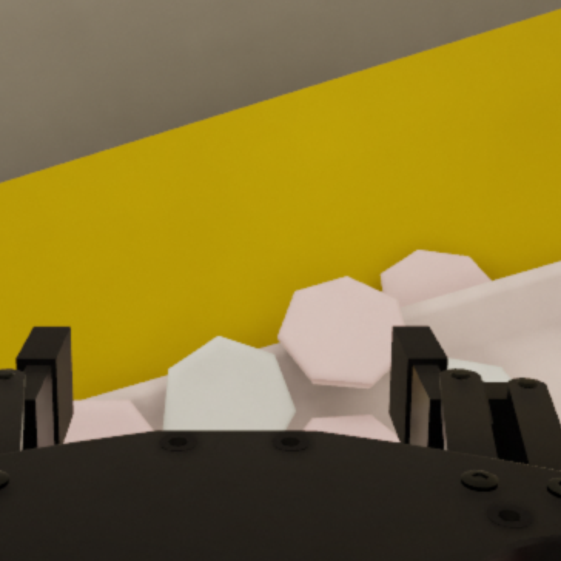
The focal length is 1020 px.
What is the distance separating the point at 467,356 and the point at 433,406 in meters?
0.240

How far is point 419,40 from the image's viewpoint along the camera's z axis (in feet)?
6.139

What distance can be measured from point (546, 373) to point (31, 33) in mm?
1401

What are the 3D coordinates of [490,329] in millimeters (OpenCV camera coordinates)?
(81, 19, 402)

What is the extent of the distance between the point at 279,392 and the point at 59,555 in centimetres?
25.8

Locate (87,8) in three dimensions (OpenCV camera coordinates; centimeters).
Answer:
(-31.5, -44.3, 162.3)

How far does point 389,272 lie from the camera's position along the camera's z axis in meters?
0.422

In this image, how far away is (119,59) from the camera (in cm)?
171.0

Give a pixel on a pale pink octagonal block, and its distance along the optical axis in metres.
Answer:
(341, 310), 0.381 metres

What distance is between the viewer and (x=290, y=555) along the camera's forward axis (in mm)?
112

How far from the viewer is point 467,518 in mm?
120

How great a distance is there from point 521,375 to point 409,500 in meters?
0.282

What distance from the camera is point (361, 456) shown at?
134 mm

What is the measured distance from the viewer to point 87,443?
13.6 cm

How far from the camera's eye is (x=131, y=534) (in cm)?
11.5
